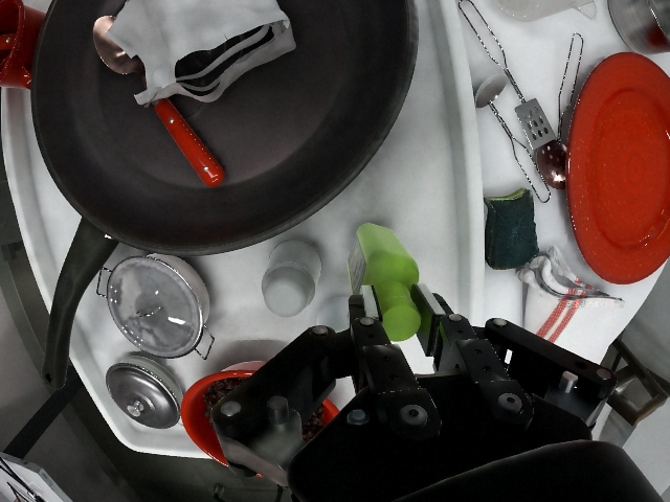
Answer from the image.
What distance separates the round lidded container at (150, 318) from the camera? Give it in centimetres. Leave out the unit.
25.4

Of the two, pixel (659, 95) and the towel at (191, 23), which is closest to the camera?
towel at (191, 23)

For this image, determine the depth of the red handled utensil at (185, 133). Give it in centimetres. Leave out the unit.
22.9

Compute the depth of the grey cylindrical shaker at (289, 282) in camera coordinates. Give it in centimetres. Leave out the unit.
20.9

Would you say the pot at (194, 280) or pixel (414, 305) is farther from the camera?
pot at (194, 280)

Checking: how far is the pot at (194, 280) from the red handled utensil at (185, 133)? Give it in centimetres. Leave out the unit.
12.3

